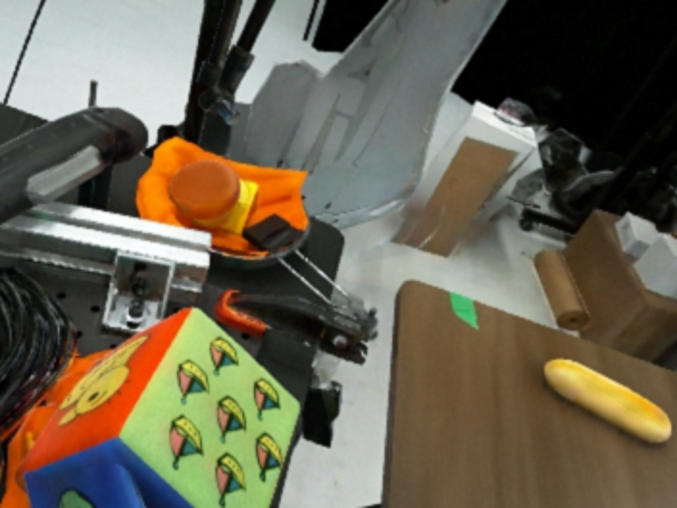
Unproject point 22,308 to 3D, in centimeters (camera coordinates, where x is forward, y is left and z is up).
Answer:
(32.0, 18.1, -3.2)

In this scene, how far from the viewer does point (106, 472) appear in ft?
0.71

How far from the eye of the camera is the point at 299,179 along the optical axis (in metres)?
0.55

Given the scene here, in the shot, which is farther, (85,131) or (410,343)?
(410,343)

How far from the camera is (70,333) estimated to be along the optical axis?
34.0cm

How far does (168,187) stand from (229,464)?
0.992 feet

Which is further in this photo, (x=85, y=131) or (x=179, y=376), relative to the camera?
(x=85, y=131)

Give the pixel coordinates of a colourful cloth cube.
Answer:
[164,462]

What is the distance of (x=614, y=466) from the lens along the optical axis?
0.50 meters

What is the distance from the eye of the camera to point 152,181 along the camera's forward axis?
47.9 centimetres

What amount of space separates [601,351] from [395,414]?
0.26 meters

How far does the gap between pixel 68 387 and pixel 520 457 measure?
33.4 centimetres

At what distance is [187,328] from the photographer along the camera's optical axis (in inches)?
10.16

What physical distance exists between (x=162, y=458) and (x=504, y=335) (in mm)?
422

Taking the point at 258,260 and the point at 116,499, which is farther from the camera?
the point at 258,260

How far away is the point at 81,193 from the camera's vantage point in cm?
46.8

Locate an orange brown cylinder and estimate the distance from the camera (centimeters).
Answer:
[195,193], 46.9 centimeters

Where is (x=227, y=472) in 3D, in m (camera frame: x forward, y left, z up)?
(0.239, 0.045, -0.087)

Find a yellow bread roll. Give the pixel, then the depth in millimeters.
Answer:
(633,414), 529 millimeters

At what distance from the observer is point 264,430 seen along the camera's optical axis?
266 millimetres
